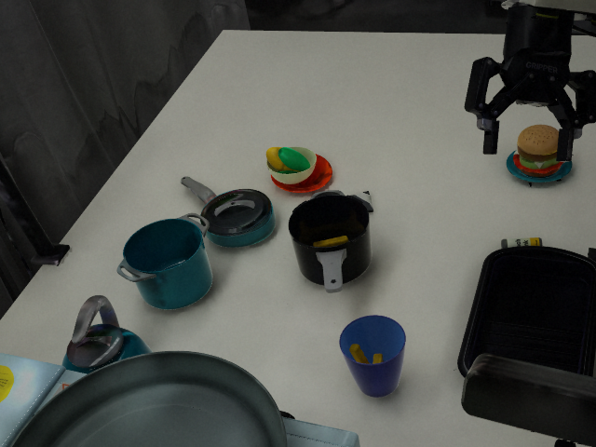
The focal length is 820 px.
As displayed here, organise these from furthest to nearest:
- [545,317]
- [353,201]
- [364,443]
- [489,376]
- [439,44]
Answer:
[439,44] > [353,201] > [545,317] > [364,443] > [489,376]

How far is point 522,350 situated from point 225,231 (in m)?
0.469

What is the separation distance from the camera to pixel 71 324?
117.8 cm

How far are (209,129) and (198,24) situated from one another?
3.580 ft

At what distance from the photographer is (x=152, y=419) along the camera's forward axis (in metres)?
0.758

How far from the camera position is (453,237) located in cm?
119.3

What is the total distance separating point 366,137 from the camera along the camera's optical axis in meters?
1.422

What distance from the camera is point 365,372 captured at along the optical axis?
3.106 ft

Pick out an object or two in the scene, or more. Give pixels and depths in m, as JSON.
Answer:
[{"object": "toy hamburger", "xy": [533, 141], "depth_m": 1.228}, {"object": "black pot", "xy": [322, 218], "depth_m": 1.204}, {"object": "teal pot", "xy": [161, 265], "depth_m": 1.236}, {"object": "blue cup", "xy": [368, 330], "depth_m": 1.003}]

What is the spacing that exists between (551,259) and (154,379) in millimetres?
574

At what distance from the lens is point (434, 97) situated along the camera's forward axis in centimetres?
148.6

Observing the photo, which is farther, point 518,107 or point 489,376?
point 518,107

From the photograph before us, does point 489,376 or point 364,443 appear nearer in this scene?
point 489,376

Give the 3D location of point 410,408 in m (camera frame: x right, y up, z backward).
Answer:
(0.133, -0.220, -0.975)

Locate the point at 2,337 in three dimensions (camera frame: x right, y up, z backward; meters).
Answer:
(-0.422, -0.163, -1.180)

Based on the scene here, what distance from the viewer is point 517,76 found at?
898 mm

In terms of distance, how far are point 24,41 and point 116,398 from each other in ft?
4.175

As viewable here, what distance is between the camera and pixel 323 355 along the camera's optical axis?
41.72 inches
